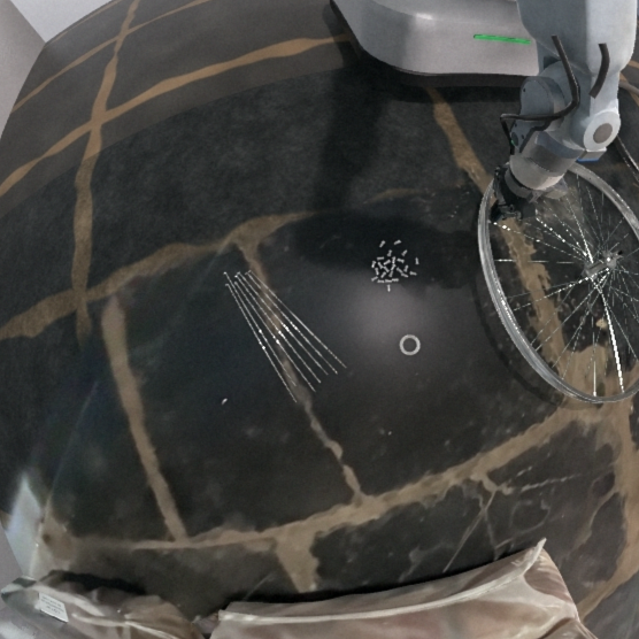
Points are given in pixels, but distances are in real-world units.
point (522, 17) to point (403, 44) straight line: 47.0 cm.
sensor-to-silver spoked bicycle wheel at (522, 345) distance: 50.2 cm.
point (522, 17) depth estimate: 15.7 cm.
camera depth of point (501, 63): 52.3 cm.
point (403, 44) or point (505, 598) farther away: Point (403, 44).
point (244, 637) depth estimate: 38.7 cm.
camera range to point (506, 5): 40.4 cm.
